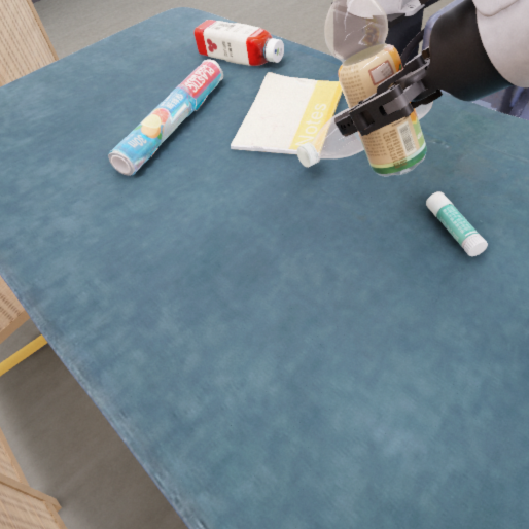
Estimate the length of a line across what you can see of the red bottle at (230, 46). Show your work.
Actual size ≈ 7.4 cm
Edge pixels: (228, 61), (235, 22)
Size in pixels = √((235 - 228)² + (61 - 22)²) = 40 px
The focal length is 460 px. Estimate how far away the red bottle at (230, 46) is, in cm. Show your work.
Depth = focal length · actual size / size in pixels = 460 · 7.4 / 40 = 85.1 cm
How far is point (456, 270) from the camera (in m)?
0.53
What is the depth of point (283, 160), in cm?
70.6
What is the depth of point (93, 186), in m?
0.72
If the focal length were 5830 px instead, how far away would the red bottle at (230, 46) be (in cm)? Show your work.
Depth = focal length · actual size / size in pixels = 5830 · 7.4 / 40 = 1078.5 cm
